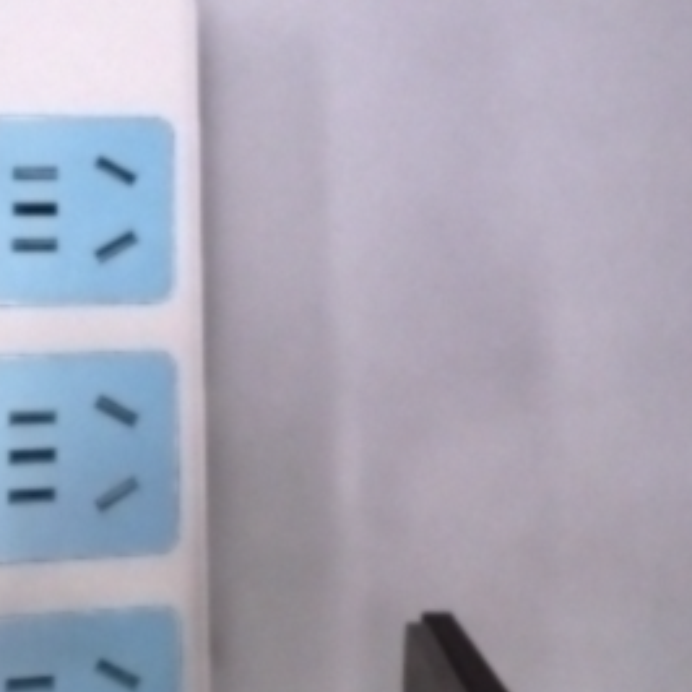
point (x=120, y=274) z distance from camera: 90 mm
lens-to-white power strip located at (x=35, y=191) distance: 82 mm
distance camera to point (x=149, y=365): 94 mm
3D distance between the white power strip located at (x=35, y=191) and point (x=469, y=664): 94 mm
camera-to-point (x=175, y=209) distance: 92 mm
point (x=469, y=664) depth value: 97 mm
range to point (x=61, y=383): 88 mm
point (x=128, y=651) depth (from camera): 99 mm
